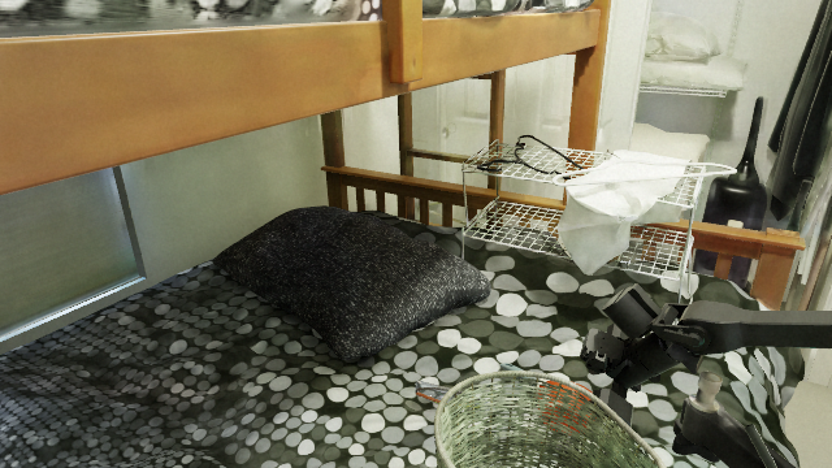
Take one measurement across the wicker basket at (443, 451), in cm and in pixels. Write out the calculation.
Real size ≈ 24.2 cm
Edges: (434, 419), (621, 419)
Apparent size = 621 - 434 = 187 px
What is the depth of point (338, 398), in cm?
108.3
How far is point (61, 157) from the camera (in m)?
0.363
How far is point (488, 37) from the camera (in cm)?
89.0
